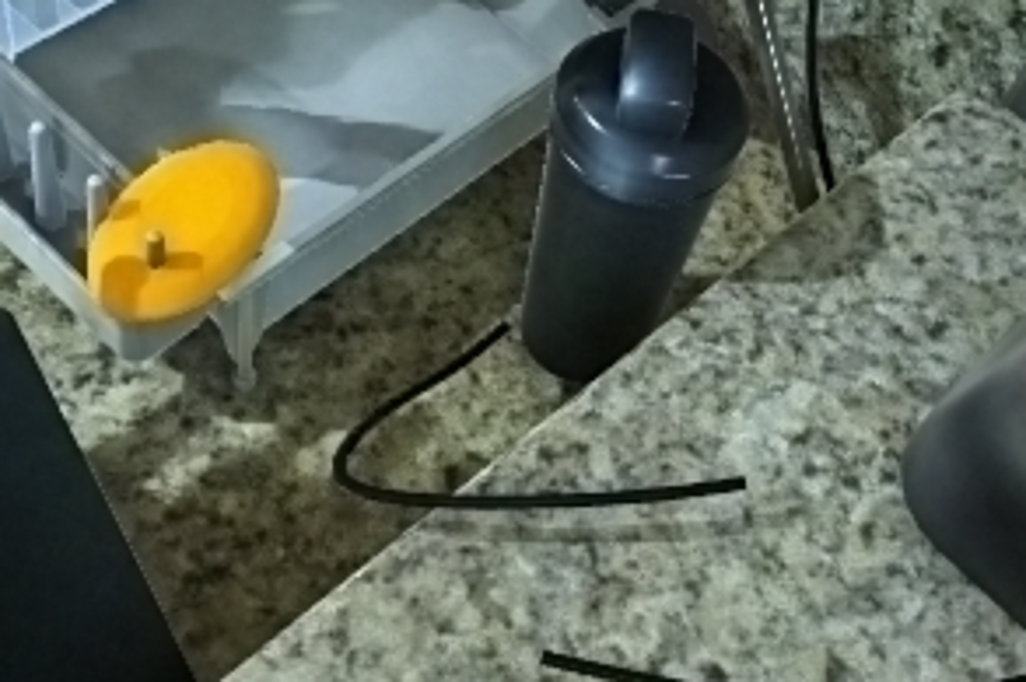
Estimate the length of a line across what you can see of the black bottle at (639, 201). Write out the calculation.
True size ≈ 7.8 cm
Opposite edges: (543, 169), (703, 223)
Size in pixels = sqrt((703 - 543)^2 + (223 - 169)^2) = 169 px
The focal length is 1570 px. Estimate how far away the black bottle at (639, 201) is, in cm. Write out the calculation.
Distance = focal length * true size / size in pixels = 1570 * 7.8 / 169 = 72.5 cm
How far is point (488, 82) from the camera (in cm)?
92.1
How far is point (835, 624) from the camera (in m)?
0.65
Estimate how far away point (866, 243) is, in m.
0.78
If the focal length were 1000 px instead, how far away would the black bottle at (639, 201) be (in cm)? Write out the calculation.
Distance = focal length * true size / size in pixels = 1000 * 7.8 / 169 = 46.2 cm
